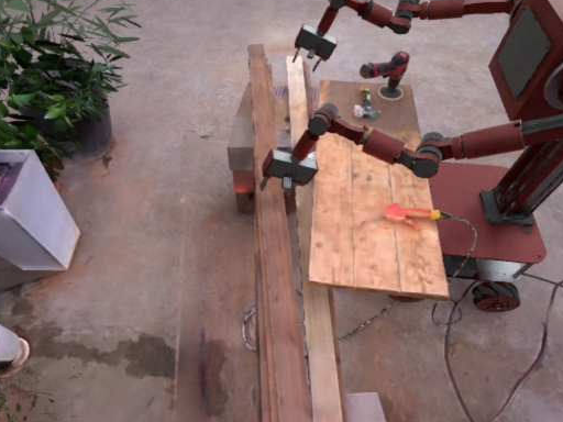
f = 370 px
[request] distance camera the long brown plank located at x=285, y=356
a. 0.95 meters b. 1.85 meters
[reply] a.
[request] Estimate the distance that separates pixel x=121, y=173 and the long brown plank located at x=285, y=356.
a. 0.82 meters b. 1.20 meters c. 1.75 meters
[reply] c.
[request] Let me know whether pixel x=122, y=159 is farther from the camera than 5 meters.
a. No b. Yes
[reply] a.
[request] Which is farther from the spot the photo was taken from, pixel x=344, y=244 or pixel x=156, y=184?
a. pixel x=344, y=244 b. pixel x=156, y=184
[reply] b.
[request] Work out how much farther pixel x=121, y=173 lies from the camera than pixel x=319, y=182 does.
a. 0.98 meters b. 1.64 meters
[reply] a.
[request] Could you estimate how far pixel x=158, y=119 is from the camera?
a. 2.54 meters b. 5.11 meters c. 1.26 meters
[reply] a.
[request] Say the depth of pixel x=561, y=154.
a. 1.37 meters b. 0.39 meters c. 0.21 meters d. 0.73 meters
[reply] a.
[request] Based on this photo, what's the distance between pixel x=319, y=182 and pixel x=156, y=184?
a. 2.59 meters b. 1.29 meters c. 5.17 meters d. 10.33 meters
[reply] b.
